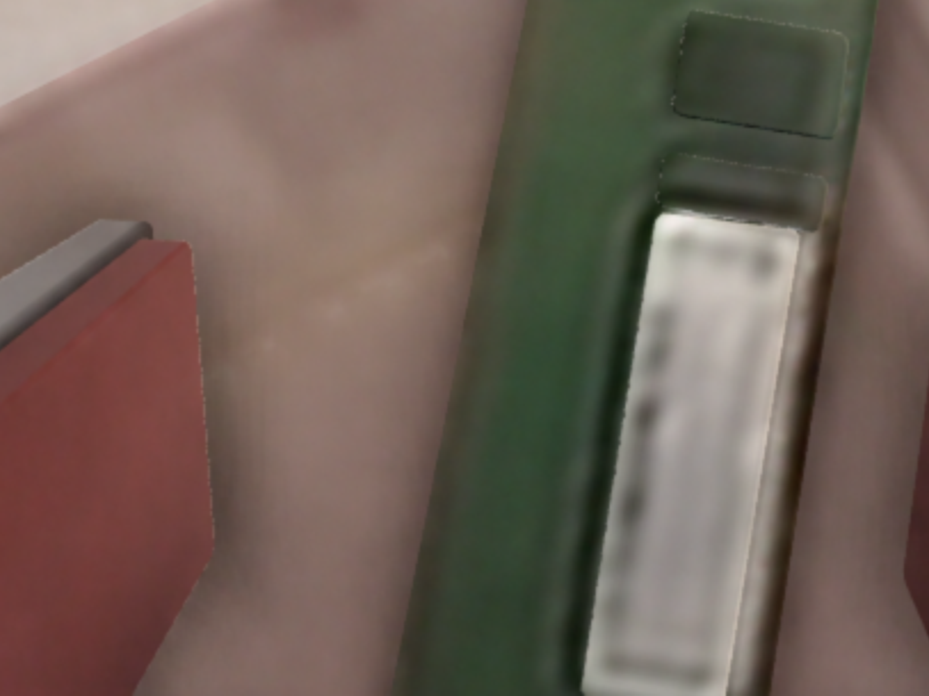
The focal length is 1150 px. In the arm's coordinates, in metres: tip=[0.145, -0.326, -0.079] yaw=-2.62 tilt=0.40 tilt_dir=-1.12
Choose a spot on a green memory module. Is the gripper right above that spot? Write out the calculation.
Green memory module: at (672, 496)
Spot straight below the gripper: (559, 402)
Offset right in the image: about 0.009 m
Offset up in the image: about -0.008 m
Image right, in the arm's axes = (cos(yaw), sin(yaw)) = (cos(-2.62), sin(-2.62)) = (-0.867, -0.498)
Image up, in the arm's axes = (-sin(yaw), cos(yaw)) = (0.498, -0.867)
Move = offset right * image right + offset up * image up = 0.009 * (-0.867, -0.498) + (-0.008) * (0.498, -0.867) = (-0.012, 0.002) m
Goal = tip + move = (0.145, -0.326) + (-0.012, 0.002) = (0.133, -0.324) m
Length of the move = sqrt((-0.012)^2 + 0.002^2) = 0.012 m
Lined up (within 0.02 m)? 0.012 < 0.02, so yes
